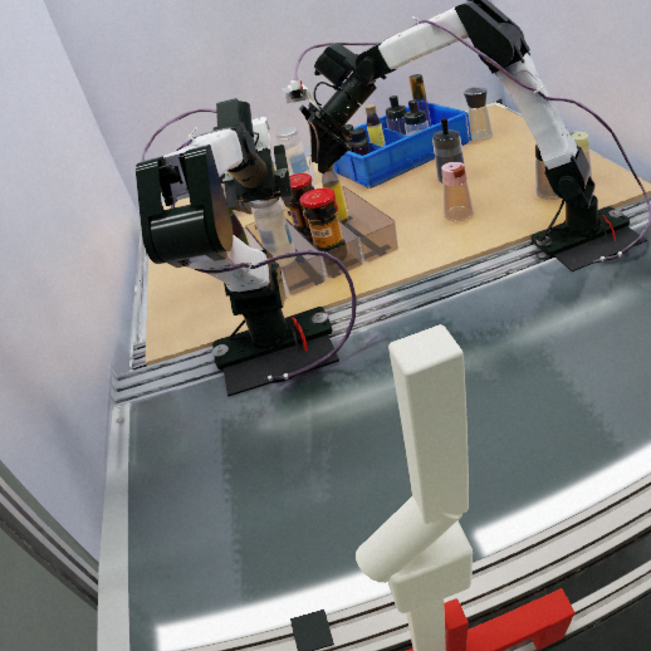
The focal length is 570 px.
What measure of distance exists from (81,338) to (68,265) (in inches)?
5.44

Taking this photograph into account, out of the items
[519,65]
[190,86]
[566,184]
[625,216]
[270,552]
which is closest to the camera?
[270,552]

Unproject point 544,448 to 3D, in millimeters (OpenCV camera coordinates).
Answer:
(275, 155, 666)

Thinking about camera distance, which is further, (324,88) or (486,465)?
(324,88)

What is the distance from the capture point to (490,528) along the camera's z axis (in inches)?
23.64

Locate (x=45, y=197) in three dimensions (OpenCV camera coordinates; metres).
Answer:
(-0.479, -0.215, 0.875)

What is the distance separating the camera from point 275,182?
994 millimetres

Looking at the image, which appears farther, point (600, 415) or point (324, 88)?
point (324, 88)

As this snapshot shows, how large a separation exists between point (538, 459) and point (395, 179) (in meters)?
0.85

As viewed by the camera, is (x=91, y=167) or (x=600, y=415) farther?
(x=91, y=167)

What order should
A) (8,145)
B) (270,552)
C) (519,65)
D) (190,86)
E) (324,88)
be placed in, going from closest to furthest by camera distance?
(270,552) < (8,145) < (519,65) < (190,86) < (324,88)

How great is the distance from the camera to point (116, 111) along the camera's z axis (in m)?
1.39

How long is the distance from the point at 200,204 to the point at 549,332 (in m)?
0.55

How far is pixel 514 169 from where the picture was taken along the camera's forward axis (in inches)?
49.01

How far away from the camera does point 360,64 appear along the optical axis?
967 mm

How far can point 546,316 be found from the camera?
848 millimetres

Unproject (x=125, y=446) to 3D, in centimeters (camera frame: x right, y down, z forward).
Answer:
(-30.1, 19.0, 81.6)

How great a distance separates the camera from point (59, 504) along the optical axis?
61.0 centimetres

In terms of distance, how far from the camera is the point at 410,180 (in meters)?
1.31

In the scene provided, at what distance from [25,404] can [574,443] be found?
2.207 ft

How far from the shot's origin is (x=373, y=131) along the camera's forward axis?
4.492 feet

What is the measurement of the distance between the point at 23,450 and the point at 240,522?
0.909 ft

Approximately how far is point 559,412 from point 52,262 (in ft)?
2.57
